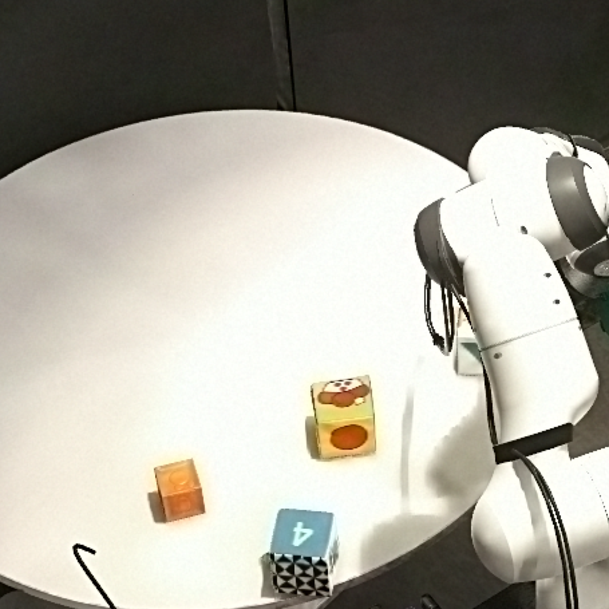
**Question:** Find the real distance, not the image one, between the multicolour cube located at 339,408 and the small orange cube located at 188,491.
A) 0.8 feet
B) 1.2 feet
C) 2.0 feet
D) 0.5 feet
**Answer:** A) 0.8 feet

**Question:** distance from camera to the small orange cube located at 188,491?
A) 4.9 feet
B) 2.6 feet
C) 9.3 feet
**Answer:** C) 9.3 feet

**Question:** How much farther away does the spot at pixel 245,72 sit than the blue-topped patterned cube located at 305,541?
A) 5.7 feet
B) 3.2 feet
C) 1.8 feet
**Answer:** B) 3.2 feet

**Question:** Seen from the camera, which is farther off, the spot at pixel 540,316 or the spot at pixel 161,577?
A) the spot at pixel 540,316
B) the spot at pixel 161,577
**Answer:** B) the spot at pixel 161,577

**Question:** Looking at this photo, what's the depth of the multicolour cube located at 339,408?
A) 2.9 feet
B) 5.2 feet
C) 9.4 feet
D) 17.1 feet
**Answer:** C) 9.4 feet

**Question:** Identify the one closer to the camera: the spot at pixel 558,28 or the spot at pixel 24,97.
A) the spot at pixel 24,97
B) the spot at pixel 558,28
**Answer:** A) the spot at pixel 24,97

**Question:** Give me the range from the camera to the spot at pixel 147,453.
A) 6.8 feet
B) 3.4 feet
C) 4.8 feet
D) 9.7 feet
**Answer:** D) 9.7 feet

